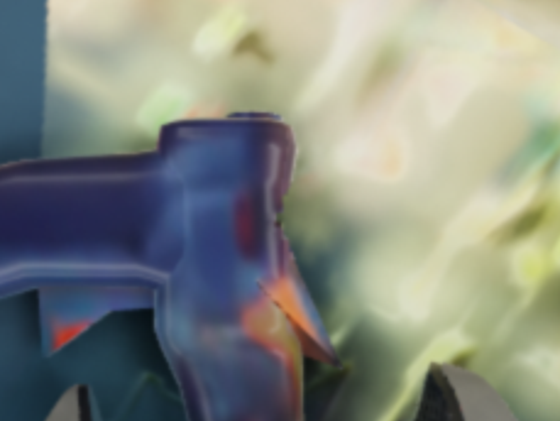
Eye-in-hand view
[request] how far away is the surface at (495, 201) from the camera in this shot
Use a full sentence.
[reply] Seen from the camera, the surface at (495, 201) lies at a depth of 139 mm.
[request] the depth at the surface at (128, 373)? Use a full sentence.
[reply] From where the picture was taken, the surface at (128, 373) is about 137 mm away.
[request] Let me know the depth of the surface at (397, 69). Use a full sentence.
[reply] The distance between the lens and the surface at (397, 69) is 141 mm.
[request] Of the two, the surface at (40, 387) and the surface at (238, 233), which one is farther back? Use a full sentence.
[reply] Comparing how far the surface at (40, 387) and the surface at (238, 233) are from the camera, the farther is the surface at (40, 387).
[request] Camera-to-surface at (556, 282) range? Use a full sentence.
[reply] The camera is separated from the surface at (556, 282) by 138 mm.
[request] What's the camera's distance to the surface at (529, 290)? Use a full sentence.
[reply] The depth of the surface at (529, 290) is 138 mm.
